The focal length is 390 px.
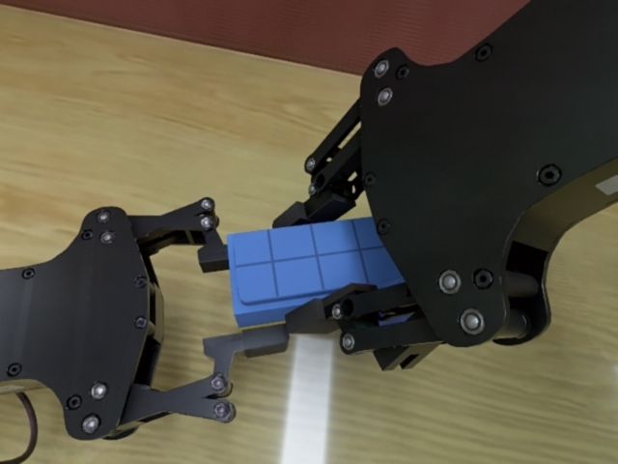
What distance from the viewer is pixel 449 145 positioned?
9.9 centimetres

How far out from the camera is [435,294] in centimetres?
9.5

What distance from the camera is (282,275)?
13.8 centimetres

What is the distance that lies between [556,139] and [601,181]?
0.039 feet

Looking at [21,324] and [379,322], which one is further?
[379,322]

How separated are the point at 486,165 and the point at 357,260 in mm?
62

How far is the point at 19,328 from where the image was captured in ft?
0.472

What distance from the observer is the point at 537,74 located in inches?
3.33

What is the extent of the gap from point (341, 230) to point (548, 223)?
2.81 inches

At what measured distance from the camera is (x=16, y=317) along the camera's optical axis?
146 millimetres

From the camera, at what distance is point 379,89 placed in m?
0.121

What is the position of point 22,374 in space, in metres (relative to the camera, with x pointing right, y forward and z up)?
(-0.100, 0.137, -0.050)

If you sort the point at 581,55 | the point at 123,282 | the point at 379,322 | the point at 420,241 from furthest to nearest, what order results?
the point at 379,322
the point at 123,282
the point at 420,241
the point at 581,55

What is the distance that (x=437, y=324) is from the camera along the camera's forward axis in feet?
0.306

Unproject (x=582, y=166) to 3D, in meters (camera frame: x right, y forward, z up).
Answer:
(0.052, 0.075, 0.012)

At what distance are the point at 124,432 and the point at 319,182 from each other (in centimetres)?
12.1

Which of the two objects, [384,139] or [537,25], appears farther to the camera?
[384,139]

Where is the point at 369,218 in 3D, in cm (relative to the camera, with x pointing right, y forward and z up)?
(2.3, 15.1, 0.5)

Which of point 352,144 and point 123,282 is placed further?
point 123,282

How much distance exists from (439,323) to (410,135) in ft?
0.166

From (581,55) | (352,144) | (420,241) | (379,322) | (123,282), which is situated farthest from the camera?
(379,322)

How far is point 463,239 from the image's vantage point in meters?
0.092

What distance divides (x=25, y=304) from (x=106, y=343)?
3.6cm
